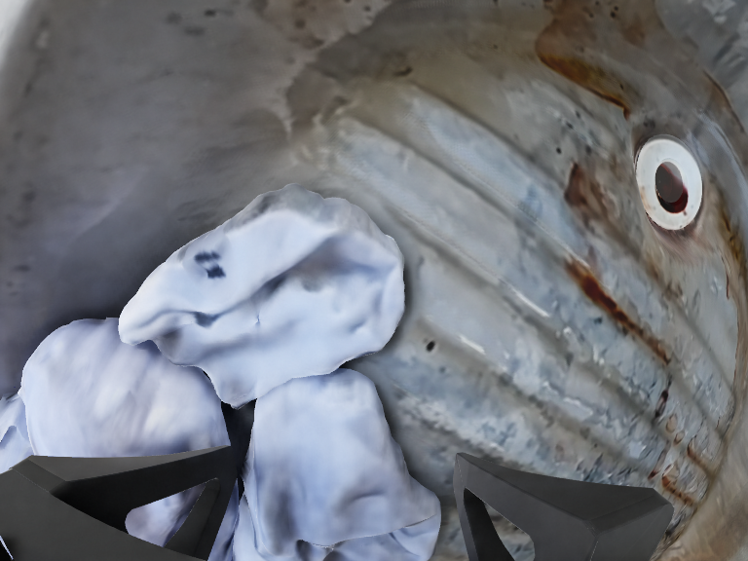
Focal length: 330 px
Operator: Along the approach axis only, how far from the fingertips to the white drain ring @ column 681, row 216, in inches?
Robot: Around 2.0 inches to go.
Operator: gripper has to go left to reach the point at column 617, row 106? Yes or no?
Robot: no
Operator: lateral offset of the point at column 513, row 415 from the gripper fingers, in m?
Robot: My estimate is 0.074 meters right.
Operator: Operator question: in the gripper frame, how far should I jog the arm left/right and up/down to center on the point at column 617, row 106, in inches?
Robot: Move 5.9 inches right and 6.5 inches up.
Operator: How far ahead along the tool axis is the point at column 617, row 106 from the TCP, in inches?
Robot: Around 1.5 inches to go.
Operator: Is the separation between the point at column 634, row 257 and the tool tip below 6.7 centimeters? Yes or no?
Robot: no
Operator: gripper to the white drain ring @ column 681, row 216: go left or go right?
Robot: Looks like right.
